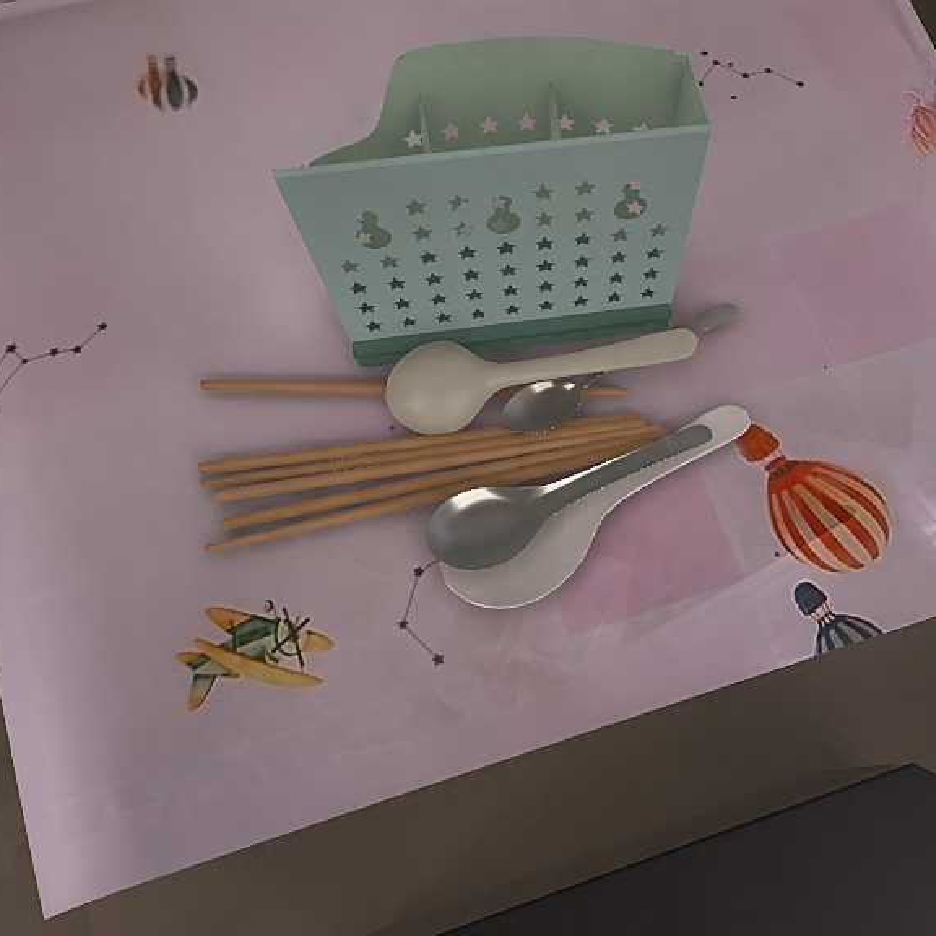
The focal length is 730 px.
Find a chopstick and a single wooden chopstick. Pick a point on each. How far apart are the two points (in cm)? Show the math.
Chopstick: at (449, 493), depth: about 39.3 cm
Single wooden chopstick: at (286, 389), depth: about 42.0 cm
Offset across the image: about 11.4 cm
Depth offset = 42.0 - 39.3 = 2.7 cm
Distance = sqrt(offset across the image^2 + depth offset^2) = sqrt(11.4^2 + 2.7^2) = 11.7 cm
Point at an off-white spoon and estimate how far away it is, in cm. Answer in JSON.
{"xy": [441, 382], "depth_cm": 39.6}
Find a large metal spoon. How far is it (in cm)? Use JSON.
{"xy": [489, 517], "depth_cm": 38.6}
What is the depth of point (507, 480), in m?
0.396
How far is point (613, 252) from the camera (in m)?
0.374
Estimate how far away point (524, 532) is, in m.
0.382
